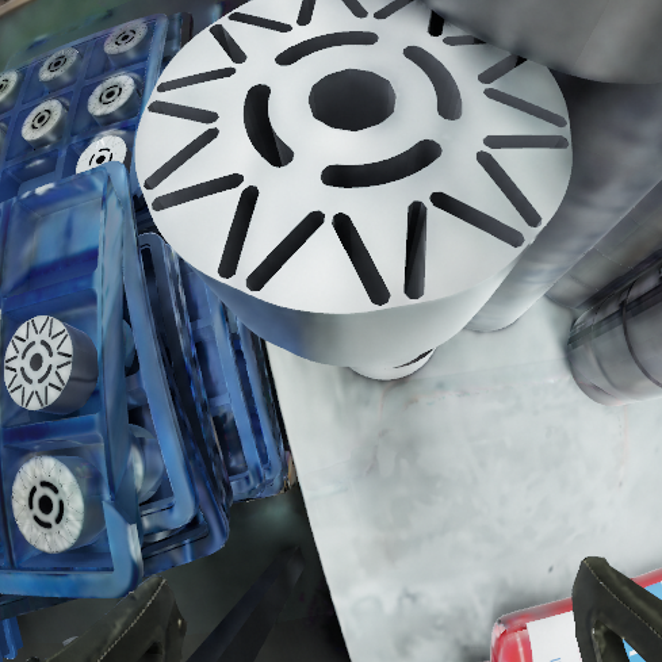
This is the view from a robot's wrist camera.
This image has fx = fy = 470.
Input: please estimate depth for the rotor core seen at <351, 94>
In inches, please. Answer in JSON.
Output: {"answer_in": 3.2}
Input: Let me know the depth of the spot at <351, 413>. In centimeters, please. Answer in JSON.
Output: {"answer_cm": 30.5}
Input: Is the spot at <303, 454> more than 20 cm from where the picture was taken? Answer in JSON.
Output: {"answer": true}
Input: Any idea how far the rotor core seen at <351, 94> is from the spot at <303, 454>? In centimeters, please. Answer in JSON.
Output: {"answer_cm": 25.4}
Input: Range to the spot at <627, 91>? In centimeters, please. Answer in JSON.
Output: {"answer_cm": 8.8}
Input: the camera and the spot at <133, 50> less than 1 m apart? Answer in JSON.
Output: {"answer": true}
